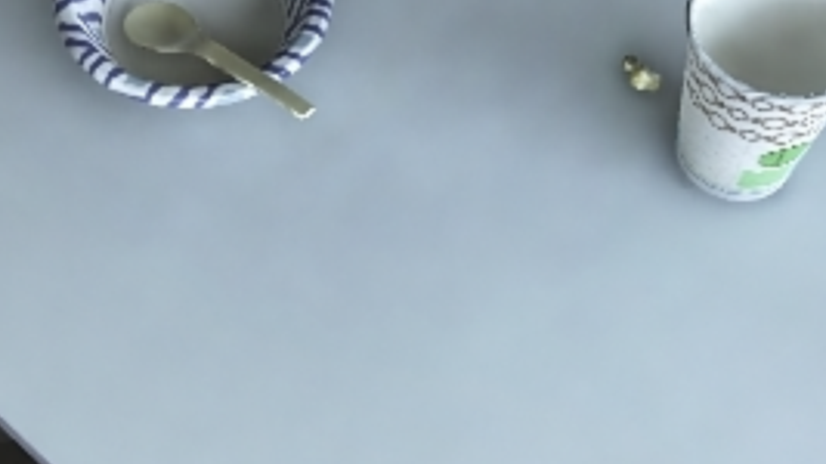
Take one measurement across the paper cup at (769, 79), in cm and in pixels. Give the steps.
Physical size ≈ 8.5 cm
Endpoints: (687, 16), (825, 123)
Size in pixels = √((825 - 687)² + (123 - 16)²) = 175 px
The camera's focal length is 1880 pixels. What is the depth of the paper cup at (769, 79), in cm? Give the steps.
Distance = focal length · physical size / size in pixels = 1880 · 8.5 / 175 = 91.3 cm
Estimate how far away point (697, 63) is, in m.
0.900
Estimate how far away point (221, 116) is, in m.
1.008
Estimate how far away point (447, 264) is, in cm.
95.6
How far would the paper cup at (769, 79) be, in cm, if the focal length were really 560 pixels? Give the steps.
Distance = focal length · physical size / size in pixels = 560 · 8.5 / 175 = 27.2 cm
